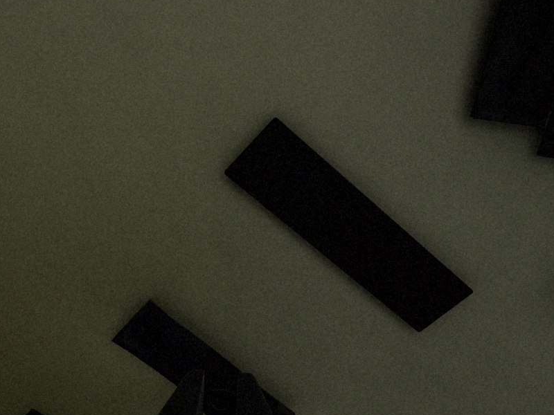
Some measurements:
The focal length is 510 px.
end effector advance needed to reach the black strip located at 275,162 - 13 mm
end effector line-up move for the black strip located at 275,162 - right by 10 mm, up by 48 mm
